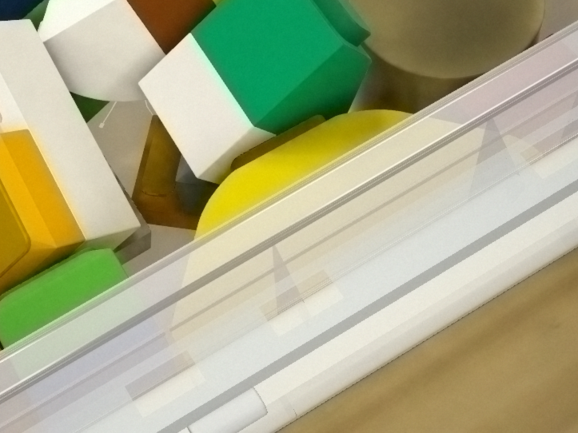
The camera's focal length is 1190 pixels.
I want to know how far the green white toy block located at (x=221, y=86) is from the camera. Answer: About 28.7 cm.
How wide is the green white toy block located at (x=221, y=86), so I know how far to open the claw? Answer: About 3.5 cm.
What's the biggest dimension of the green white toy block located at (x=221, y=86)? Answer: About 5.4 cm.
